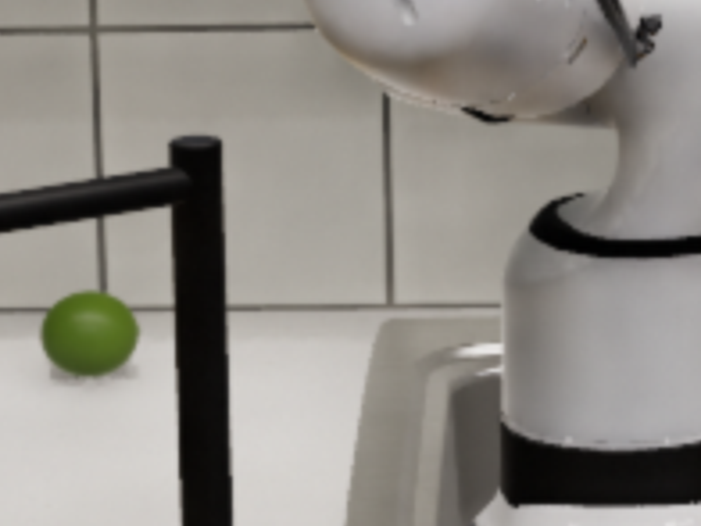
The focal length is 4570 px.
Input: Camera-to-green lime seen at (x=94, y=330) range?
Output: 3.02m
Input: depth of the point at (x=101, y=466)
Output: 2.85m
Input: Please determine whether the point at (x=380, y=62) is closer to the camera than the point at (x=241, y=66). Return a boolean.
Output: true
Input: Of the point at (x=44, y=23) and the point at (x=194, y=459), which is a longer way from the camera?
Output: the point at (x=44, y=23)
Input: I'd like the distance from the camera to the point at (x=677, y=524).
Output: 2.12m
Input: In this picture, how far from the camera is the point at (x=613, y=284)?
Output: 2.10m
Input: What's the spatial distance between the green lime seen at (x=94, y=330) and the point at (x=677, y=524)?
Output: 0.96m
